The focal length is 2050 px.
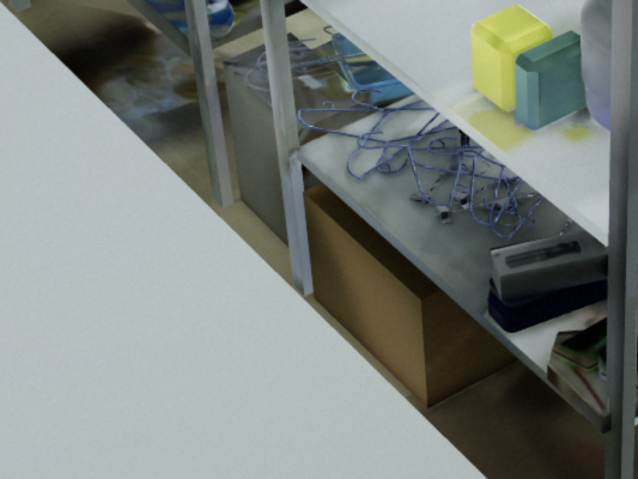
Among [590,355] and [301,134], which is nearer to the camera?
[590,355]

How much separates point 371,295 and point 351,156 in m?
0.31

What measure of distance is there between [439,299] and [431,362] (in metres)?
0.17

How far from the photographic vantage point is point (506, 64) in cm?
372.2

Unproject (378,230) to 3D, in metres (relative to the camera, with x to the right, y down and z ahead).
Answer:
(0.127, -0.019, 4.347)

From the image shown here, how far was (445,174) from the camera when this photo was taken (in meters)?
4.42

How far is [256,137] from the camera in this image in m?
4.86

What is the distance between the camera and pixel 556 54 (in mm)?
3683

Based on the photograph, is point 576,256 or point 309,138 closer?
point 576,256

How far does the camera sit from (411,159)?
433.2 cm

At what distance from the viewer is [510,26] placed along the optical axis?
12.280ft

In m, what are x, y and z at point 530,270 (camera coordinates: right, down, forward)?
(0.412, 0.059, 3.983)

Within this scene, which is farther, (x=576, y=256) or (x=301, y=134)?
(x=301, y=134)

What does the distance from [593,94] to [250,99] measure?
50.31 inches

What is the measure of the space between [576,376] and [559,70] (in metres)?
0.59

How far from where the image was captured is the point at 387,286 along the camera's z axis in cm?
443.5

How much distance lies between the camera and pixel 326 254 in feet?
15.27
